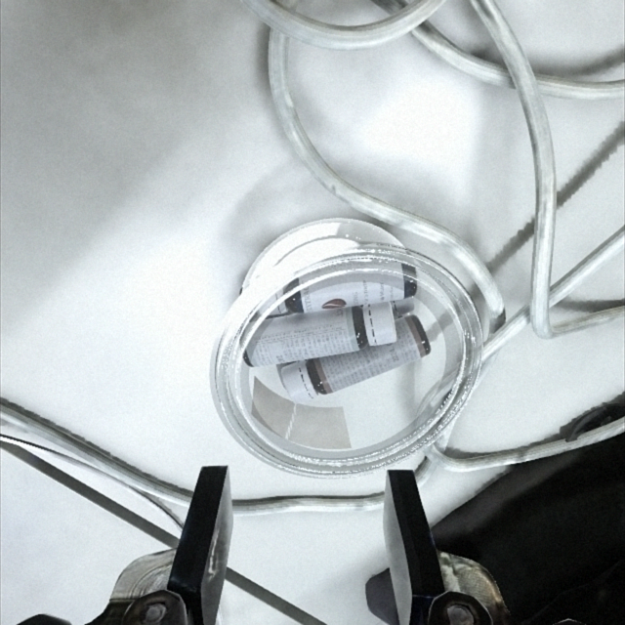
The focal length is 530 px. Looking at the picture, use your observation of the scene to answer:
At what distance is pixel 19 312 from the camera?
299 millimetres

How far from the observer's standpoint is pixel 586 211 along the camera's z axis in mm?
303

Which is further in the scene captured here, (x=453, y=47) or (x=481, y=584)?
(x=453, y=47)

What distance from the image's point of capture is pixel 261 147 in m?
0.27

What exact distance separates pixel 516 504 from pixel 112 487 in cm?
27.6

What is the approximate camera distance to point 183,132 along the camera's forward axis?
0.27m

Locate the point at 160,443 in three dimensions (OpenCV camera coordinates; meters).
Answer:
(-0.099, 0.086, 0.348)

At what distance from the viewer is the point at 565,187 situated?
0.969ft

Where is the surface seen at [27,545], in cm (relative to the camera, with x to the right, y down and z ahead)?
(-20.1, 16.4, 37.6)

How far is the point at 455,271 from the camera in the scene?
12.30 inches

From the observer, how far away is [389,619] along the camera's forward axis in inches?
16.38

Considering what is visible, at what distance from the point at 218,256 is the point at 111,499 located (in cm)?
19.4

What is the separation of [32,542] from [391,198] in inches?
13.35

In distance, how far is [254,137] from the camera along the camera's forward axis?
269 millimetres

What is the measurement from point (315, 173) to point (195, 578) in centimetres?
17.6

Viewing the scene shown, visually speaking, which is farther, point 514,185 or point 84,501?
point 84,501

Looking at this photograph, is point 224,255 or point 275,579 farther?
point 275,579

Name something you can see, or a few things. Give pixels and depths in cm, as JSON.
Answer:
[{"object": "clear plastic container", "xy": [368, 232], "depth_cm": 26.5}, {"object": "tangled cables", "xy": [284, 13], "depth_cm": 18.5}]
